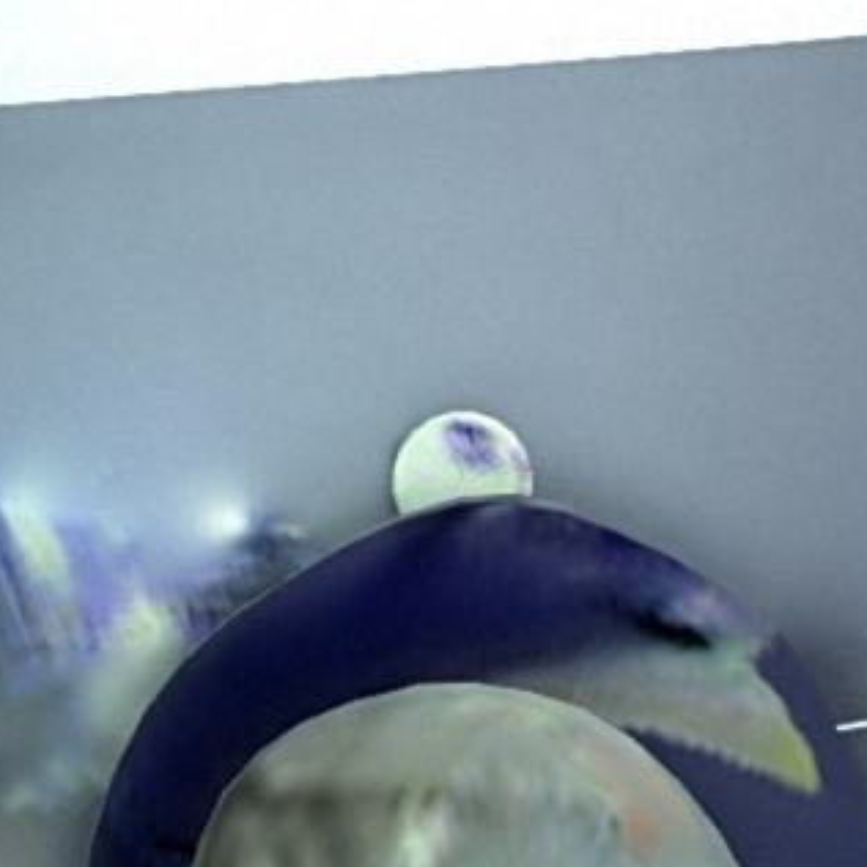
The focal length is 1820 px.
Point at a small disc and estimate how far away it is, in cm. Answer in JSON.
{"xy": [443, 462], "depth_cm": 26.6}
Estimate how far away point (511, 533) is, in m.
0.248
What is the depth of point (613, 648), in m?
0.237
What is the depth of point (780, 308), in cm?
27.2
